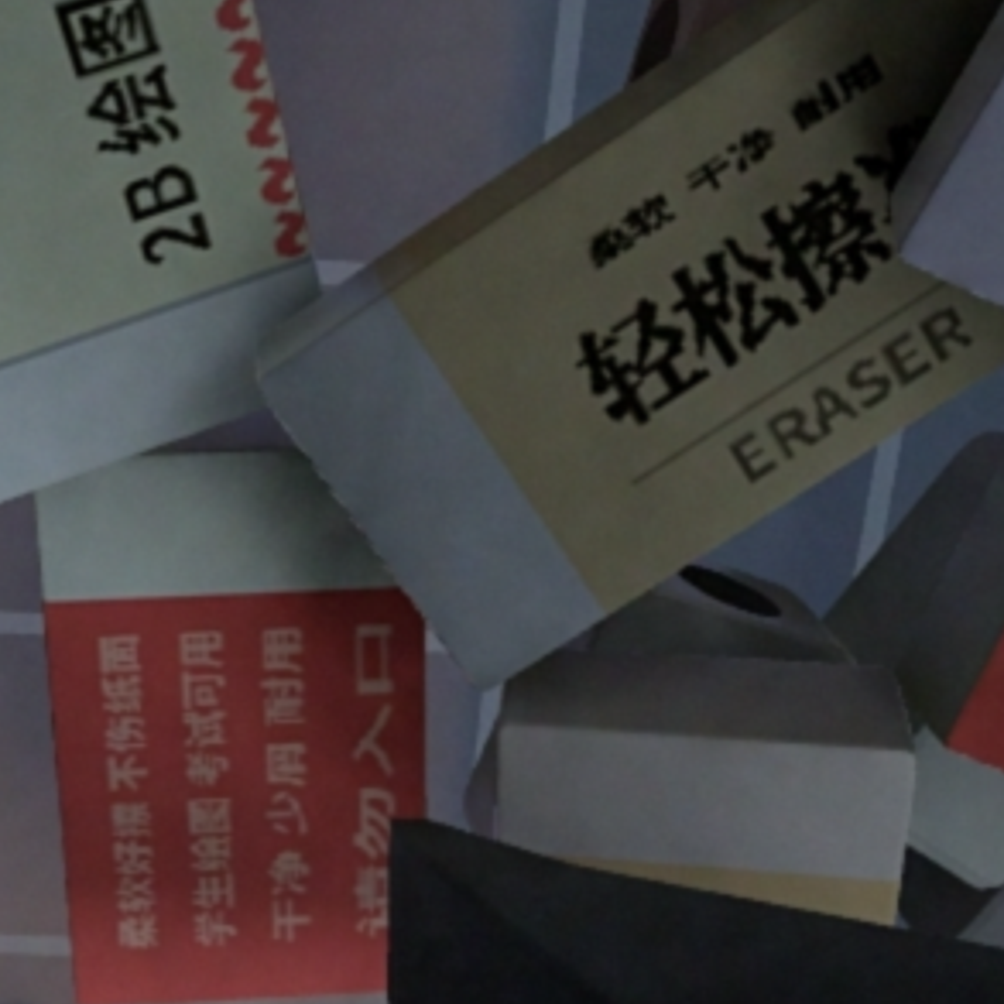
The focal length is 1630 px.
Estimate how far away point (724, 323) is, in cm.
9.8
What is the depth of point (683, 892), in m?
0.06
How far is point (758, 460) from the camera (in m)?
0.10
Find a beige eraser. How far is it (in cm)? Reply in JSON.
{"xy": [484, 388], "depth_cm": 9.9}
